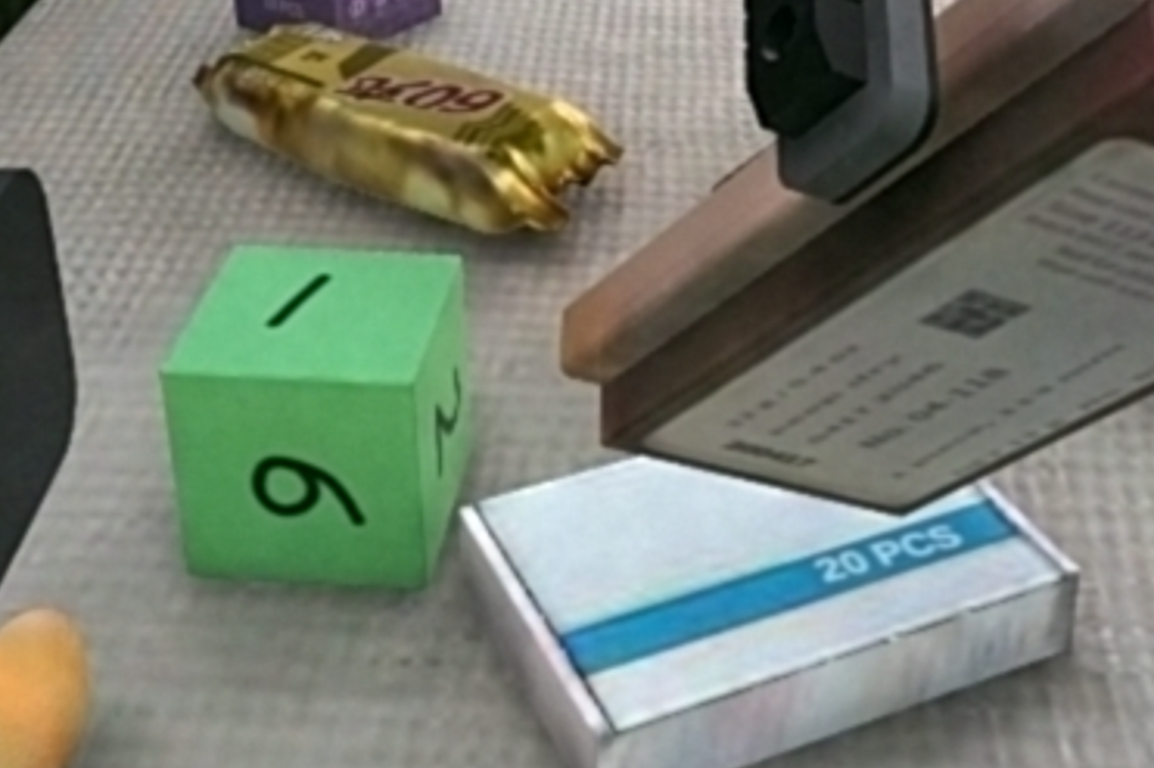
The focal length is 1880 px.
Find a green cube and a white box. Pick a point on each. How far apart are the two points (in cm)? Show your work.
Green cube: pixel (306, 443), depth ≈ 48.2 cm
White box: pixel (875, 617), depth ≈ 45.4 cm
Difference in the image plane ≈ 14.8 cm
Depth difference = 48.2 - 45.4 = 2.8 cm
Total distance = sqrt(difference in the image plane^2 + depth difference^2) = sqrt(14.8^2 + 2.8^2) = 15.1 cm
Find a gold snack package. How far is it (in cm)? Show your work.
Location: (334, 104)
Edges: (215, 63), (582, 186)
Span in the image = sqrt((582 - 215)^2 + (186 - 63)^2) = 387 px
Physical span ≈ 15.6 cm
Depth = focal length * physical span / span in the image = 1880 * 15.6 / 387 = 75.8 cm
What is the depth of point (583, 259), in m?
0.663
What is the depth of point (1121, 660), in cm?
47.8
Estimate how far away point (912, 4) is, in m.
0.211
